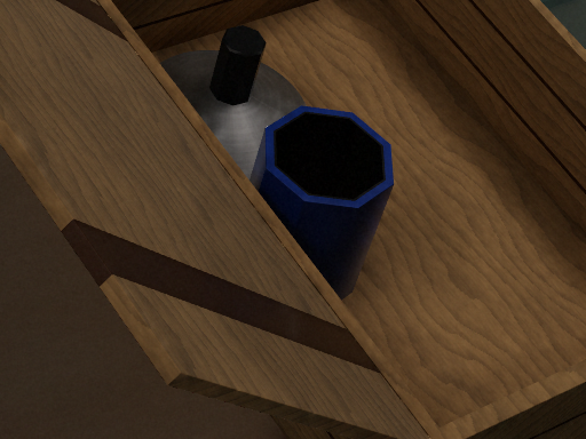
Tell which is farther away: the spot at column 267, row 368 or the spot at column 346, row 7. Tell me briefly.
That would be the spot at column 346, row 7.
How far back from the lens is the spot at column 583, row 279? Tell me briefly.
62.3 cm from the camera.
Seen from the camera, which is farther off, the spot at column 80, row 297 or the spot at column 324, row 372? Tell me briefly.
The spot at column 80, row 297 is more distant.
